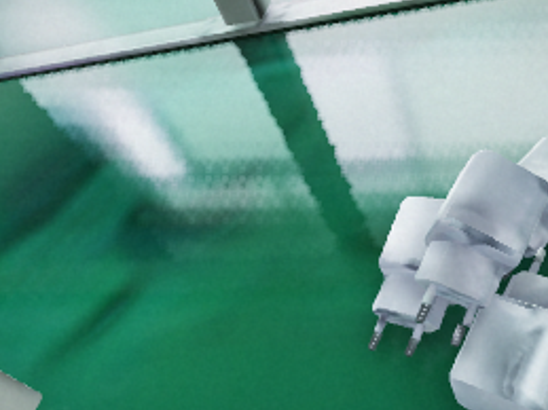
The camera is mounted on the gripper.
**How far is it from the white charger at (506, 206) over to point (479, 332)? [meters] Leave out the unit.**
0.054

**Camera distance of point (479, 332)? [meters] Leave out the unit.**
0.190

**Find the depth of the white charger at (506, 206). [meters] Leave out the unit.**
0.203

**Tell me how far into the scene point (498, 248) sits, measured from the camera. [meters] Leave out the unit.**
0.195

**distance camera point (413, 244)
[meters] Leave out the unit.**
0.237

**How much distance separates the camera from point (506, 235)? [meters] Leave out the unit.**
0.197

